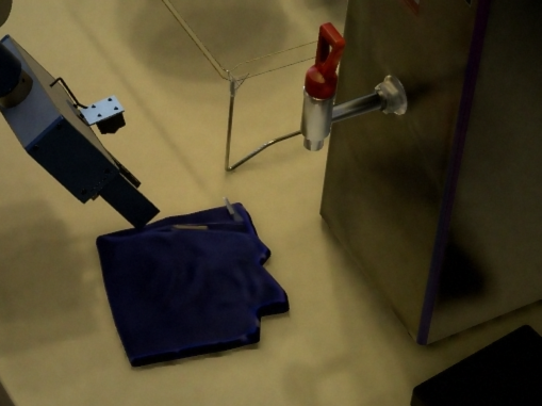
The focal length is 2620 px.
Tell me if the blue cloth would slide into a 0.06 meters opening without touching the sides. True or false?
False
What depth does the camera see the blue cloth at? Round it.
2.3 meters
